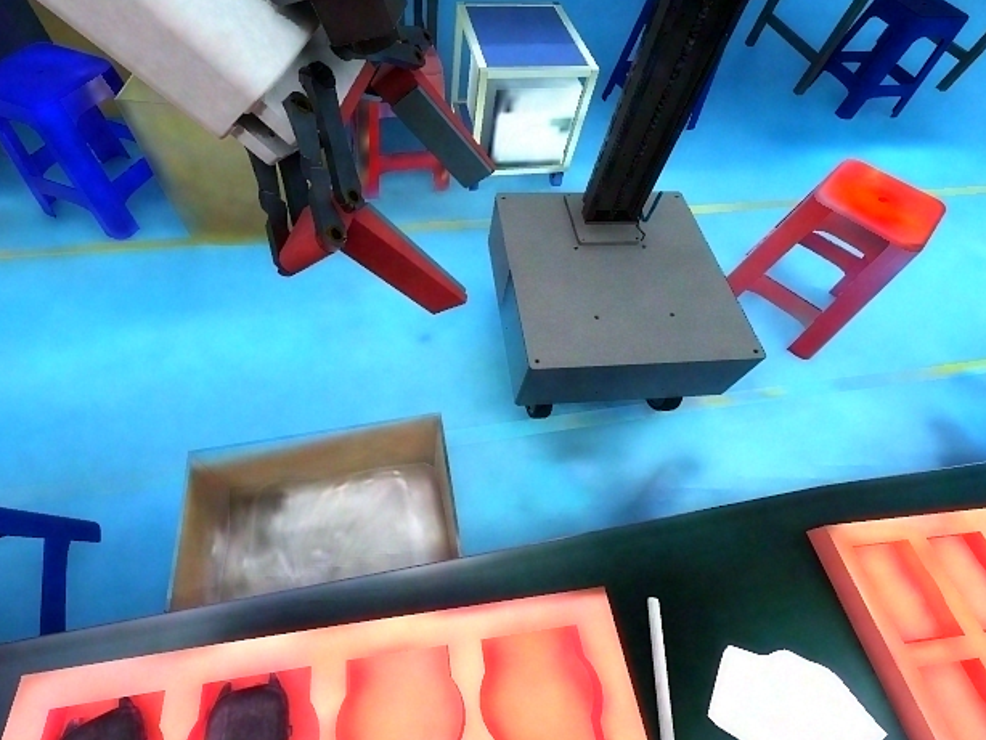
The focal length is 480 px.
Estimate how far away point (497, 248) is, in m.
1.351
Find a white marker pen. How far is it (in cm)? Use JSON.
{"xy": [667, 739], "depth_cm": 38.7}
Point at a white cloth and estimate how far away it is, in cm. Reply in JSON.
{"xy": [761, 708], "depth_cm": 40.9}
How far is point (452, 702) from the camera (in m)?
0.275
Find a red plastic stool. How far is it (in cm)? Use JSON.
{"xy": [877, 212], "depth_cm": 129.5}
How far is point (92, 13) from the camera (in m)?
0.135
